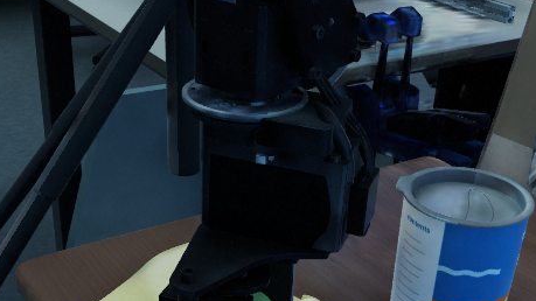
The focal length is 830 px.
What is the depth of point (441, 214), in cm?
41.7
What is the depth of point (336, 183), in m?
0.256
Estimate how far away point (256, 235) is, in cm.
27.3
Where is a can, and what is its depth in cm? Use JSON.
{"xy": [480, 233], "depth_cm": 39.7}
